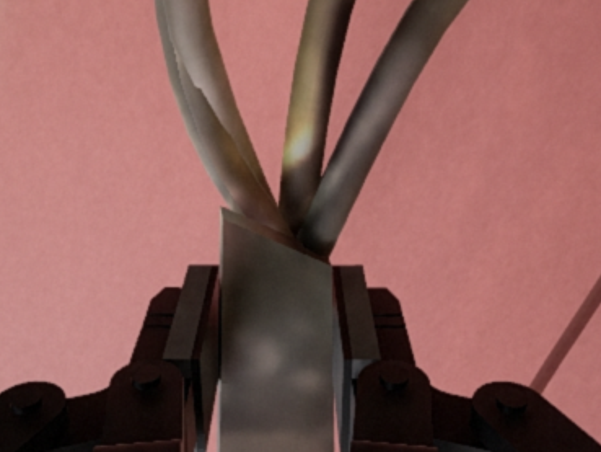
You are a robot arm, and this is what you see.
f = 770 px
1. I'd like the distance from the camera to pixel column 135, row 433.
11.7 cm
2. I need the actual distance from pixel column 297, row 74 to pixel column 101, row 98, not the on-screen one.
10.4 cm
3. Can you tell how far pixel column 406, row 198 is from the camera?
23.4 cm
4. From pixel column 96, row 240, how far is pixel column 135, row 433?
13.4 cm
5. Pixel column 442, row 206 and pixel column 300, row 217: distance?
9.4 cm
